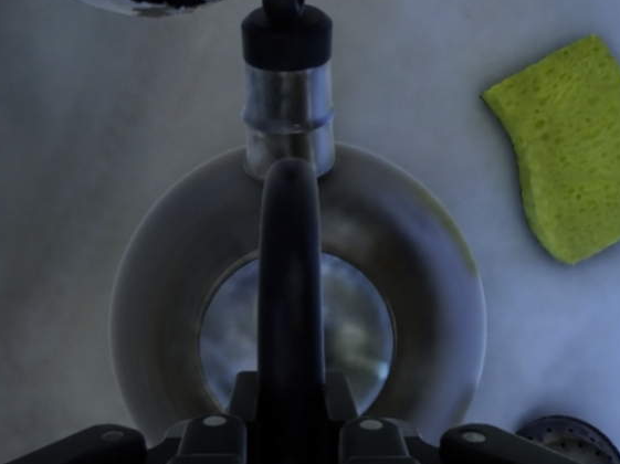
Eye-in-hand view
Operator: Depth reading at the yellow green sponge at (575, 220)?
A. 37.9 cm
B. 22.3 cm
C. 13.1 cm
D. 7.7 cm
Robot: A.
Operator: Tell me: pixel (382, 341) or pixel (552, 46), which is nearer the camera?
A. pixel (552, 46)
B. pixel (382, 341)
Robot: B.
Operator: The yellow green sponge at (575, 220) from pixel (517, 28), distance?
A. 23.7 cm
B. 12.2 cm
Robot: B.
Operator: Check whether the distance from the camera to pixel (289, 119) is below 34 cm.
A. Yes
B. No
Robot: A.
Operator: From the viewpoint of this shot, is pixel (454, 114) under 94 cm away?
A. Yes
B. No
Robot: A.
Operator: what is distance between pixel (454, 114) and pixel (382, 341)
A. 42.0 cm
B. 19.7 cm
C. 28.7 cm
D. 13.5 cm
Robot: B.
